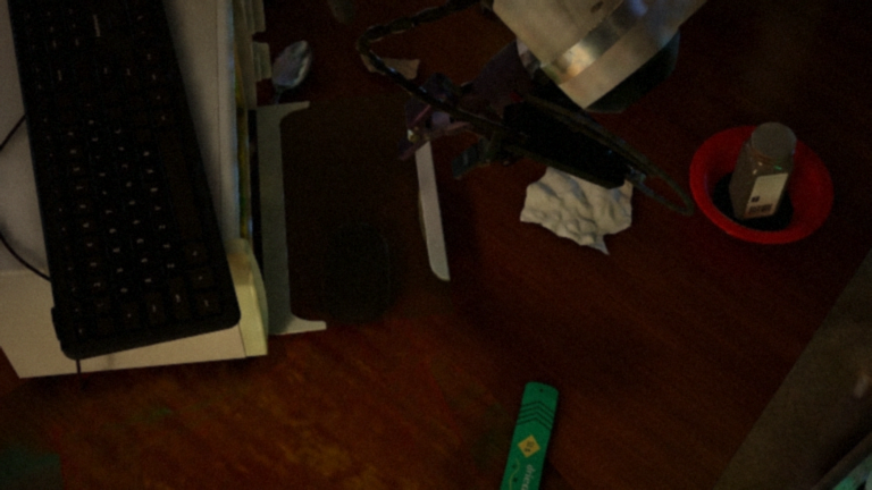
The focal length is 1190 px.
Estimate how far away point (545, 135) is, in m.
0.996
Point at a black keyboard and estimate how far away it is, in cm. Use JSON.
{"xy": [90, 73], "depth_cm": 104.7}
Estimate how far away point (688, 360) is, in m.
1.167
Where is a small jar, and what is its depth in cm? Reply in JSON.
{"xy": [757, 179], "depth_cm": 117.8}
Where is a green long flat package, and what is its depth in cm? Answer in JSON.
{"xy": [530, 415], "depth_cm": 112.0}
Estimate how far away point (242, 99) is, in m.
1.253
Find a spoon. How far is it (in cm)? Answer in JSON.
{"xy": [288, 75], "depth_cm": 134.7}
